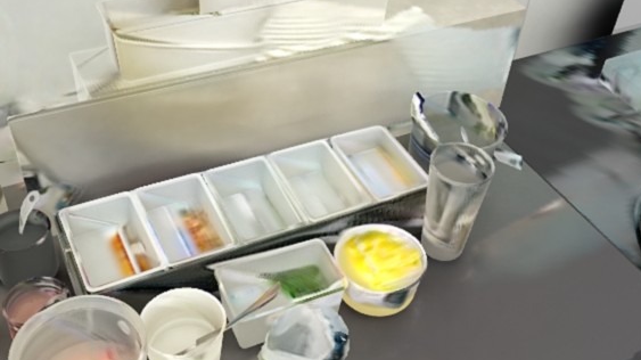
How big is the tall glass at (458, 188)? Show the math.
Real size ≈ 15.9 cm
Edge pixels: (451, 259), (464, 143)
Apparent size = √((464 − 451)² + (259 − 143)²) = 117 px
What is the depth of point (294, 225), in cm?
91.4
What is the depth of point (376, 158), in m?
1.081
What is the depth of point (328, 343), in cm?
79.9
